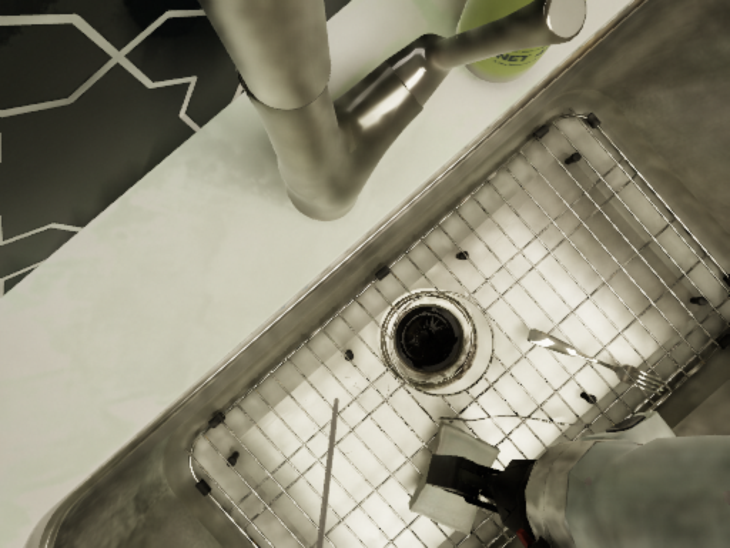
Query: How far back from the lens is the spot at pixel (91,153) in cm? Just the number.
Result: 24.6
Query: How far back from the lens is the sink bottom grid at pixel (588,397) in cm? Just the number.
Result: 53.7
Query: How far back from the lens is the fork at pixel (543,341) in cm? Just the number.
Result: 52.9
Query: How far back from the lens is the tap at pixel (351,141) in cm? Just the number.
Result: 23.6
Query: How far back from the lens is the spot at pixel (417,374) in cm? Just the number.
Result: 56.2
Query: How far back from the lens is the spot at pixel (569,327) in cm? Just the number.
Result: 56.1
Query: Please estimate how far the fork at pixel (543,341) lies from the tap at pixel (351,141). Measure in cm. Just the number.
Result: 40.0
